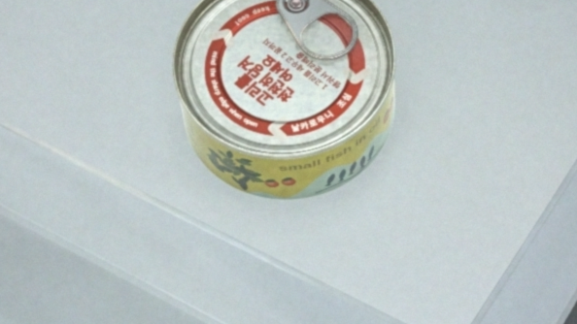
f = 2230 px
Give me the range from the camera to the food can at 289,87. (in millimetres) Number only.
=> 753
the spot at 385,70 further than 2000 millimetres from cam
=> no
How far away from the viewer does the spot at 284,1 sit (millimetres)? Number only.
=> 768
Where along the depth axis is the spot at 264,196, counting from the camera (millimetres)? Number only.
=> 763
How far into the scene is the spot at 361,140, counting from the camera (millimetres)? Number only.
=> 748
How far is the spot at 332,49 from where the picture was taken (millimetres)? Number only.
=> 759
